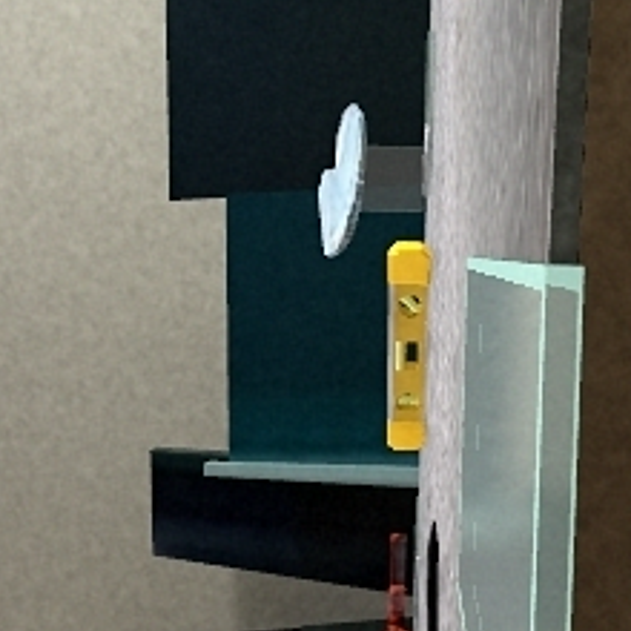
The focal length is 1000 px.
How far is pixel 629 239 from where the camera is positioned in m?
0.132

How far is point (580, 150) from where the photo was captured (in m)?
0.131

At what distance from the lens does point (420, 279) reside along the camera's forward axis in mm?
925

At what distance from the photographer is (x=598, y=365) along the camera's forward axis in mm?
135

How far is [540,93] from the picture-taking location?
0.472ft

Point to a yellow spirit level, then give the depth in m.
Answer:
[411, 425], 1.011 m
